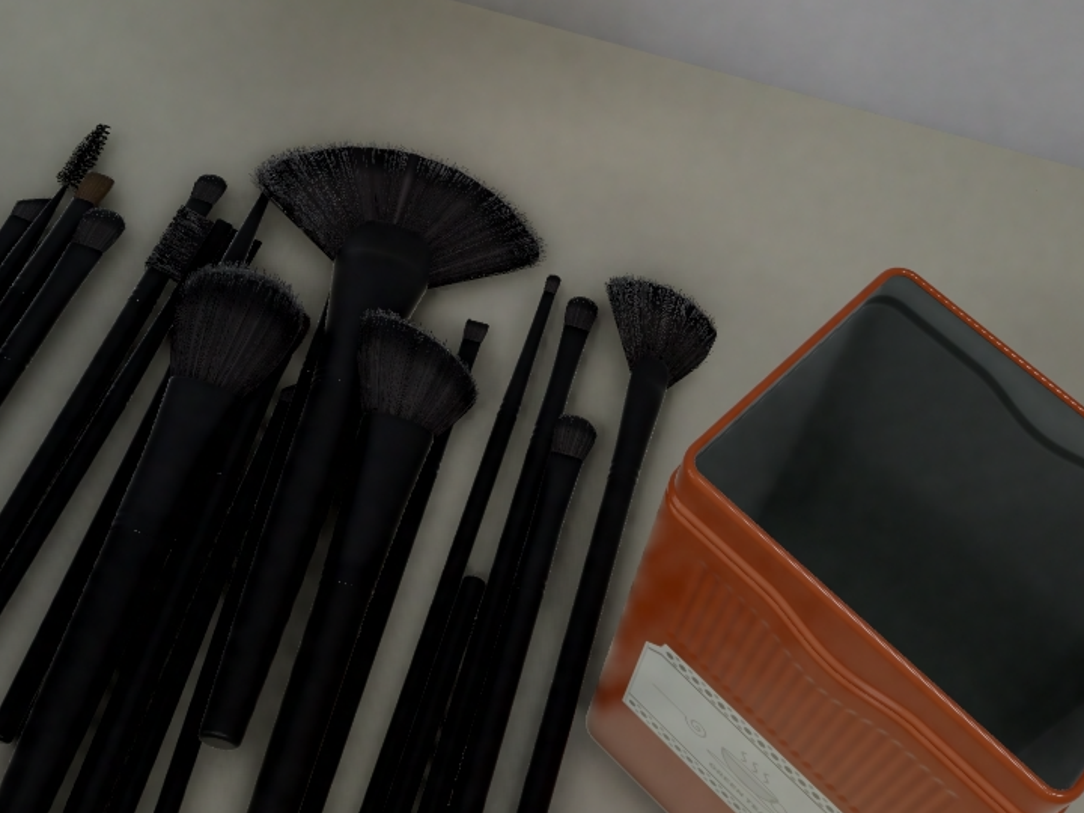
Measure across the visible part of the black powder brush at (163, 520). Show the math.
Physical size ~ 12.8 cm
Edges: (82, 742), (256, 268)
Size in the image = sqrt((256 - 82)**2 + (742 - 268)**2) = 505 px
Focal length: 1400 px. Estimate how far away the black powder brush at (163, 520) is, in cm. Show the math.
Distance from the camera = focal length * physical size / size in the image = 1400 * 12.8 / 505 = 35.5 cm
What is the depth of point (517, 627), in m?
0.35
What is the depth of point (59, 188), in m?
0.41
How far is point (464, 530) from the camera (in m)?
0.37
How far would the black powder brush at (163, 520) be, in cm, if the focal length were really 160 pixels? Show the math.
Distance from the camera = focal length * physical size / size in the image = 160 * 12.8 / 505 = 4.1 cm
